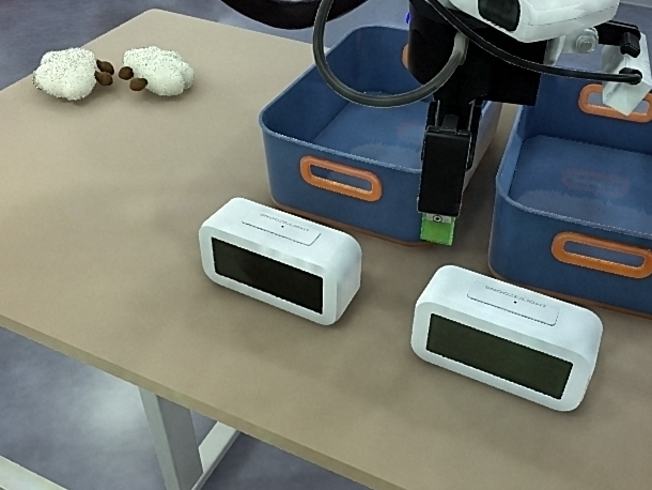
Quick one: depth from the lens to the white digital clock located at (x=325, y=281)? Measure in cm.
Measured from the camera, the white digital clock located at (x=325, y=281) is 56.4 cm away.
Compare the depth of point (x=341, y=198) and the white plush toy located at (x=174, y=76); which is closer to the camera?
Between point (x=341, y=198) and the white plush toy located at (x=174, y=76), the lens is nearest to point (x=341, y=198).
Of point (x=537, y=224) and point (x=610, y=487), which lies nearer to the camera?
Point (x=537, y=224) and point (x=610, y=487) differ in depth, and the closer of them is point (x=610, y=487).
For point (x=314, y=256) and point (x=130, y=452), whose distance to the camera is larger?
For point (x=314, y=256) versus point (x=130, y=452), the deeper object is point (x=130, y=452).
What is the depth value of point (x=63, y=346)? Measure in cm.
Looking through the camera, point (x=63, y=346) is about 59.3 cm away.
